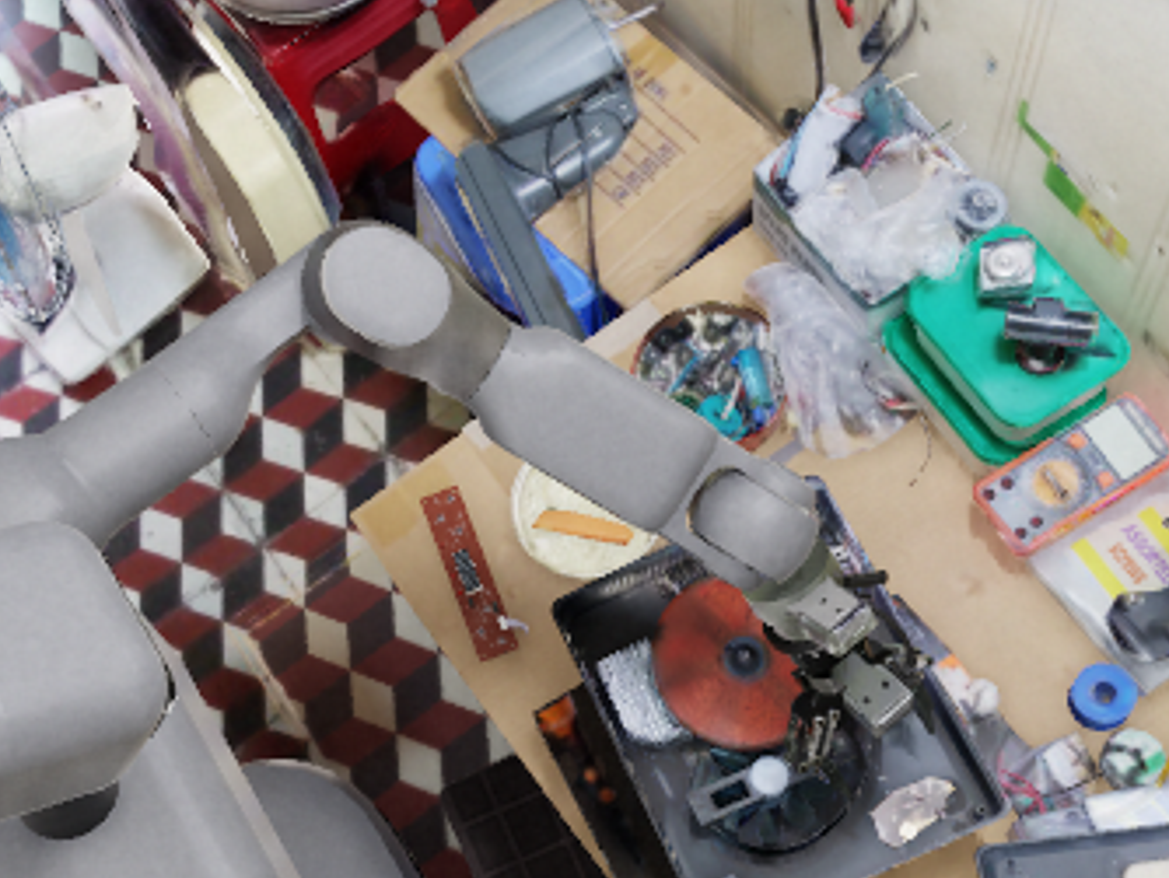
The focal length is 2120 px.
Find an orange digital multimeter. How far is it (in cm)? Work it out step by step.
Position in the image: (1062, 491)
Edges: (992, 527), (1157, 423)
Size in pixels = sqrt((1157 - 992)**2 + (527 - 423)**2) = 195 px
Physical size ~ 16.8 cm
Depth = focal length * physical size / size in pixels = 2120 * 16.8 / 195 = 182.6 cm
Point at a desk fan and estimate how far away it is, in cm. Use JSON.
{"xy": [29, 201], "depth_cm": 249.4}
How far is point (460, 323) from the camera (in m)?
1.534
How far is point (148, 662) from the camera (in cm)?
117.5
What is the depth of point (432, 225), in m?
2.473
